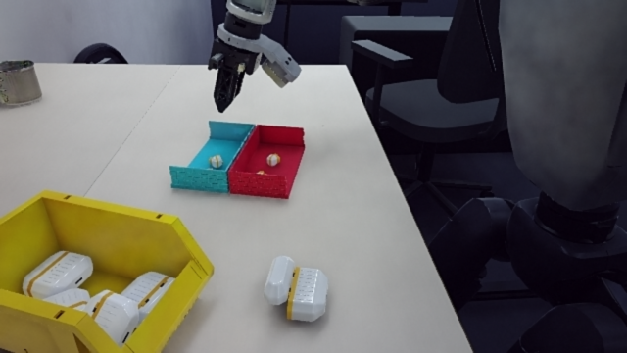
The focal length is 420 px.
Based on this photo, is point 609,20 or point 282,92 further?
point 282,92

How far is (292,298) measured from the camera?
14.04 inches

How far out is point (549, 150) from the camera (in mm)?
456

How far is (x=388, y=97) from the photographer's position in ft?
5.291

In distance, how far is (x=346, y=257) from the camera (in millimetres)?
436

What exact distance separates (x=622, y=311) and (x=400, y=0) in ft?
7.069

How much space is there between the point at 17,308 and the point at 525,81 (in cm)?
49.0

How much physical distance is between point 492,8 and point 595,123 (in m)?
0.900

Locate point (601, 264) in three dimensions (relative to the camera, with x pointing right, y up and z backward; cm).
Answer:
(34.2, -10.4, -50.0)

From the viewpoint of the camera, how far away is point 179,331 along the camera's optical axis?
1.151 ft

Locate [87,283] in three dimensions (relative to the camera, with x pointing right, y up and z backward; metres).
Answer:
(-0.209, -0.099, -0.388)

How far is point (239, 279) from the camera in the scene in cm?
40.4

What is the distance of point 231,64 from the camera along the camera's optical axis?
22.18 inches

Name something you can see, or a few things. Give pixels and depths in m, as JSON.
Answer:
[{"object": "turquoise tray", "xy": [196, 173], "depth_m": 0.523}, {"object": "hanging cable", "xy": [486, 43], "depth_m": 0.756}, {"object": "open white earbud case", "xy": [306, 308], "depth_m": 0.352}, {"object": "red tray", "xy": [292, 149], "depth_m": 0.638}]

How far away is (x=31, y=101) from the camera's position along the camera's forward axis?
2.549 ft

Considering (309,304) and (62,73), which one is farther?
(62,73)

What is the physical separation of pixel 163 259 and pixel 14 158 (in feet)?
1.253

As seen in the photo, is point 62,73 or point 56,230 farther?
point 62,73
